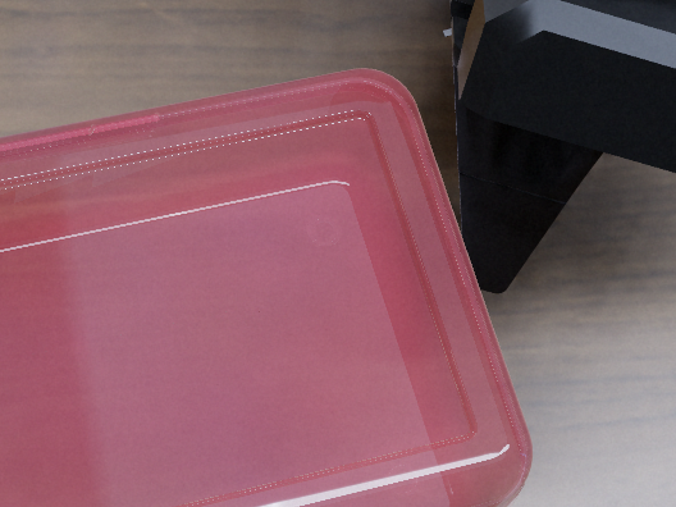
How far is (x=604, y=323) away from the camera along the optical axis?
24.28 inches

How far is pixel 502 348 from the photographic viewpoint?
1.996 ft

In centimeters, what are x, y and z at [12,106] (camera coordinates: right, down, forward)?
(-9.0, -4.0, 61.2)

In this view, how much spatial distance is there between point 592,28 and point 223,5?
197 millimetres

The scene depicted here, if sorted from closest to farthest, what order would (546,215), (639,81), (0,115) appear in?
(639,81) < (546,215) < (0,115)

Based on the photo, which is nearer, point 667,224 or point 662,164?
point 662,164

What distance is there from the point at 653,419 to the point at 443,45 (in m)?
0.125

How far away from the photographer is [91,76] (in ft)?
2.033

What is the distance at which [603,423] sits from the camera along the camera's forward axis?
0.605 metres

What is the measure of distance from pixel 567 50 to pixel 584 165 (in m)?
0.092

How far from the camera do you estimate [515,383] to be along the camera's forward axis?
1.985 feet

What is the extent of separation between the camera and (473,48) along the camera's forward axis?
0.473m

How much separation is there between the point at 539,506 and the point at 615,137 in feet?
0.512

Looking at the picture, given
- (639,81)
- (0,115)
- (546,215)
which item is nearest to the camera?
(639,81)

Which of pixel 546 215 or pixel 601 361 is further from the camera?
pixel 601 361

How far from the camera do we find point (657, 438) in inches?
23.85

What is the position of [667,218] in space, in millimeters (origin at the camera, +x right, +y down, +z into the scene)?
(94, -10, 633)

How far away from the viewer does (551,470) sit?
1.958 feet

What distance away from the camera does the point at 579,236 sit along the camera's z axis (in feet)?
2.054

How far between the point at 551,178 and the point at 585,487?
9.3cm

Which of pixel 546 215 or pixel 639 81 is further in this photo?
pixel 546 215

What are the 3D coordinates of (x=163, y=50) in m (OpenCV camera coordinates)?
(-0.049, -0.057, 0.627)
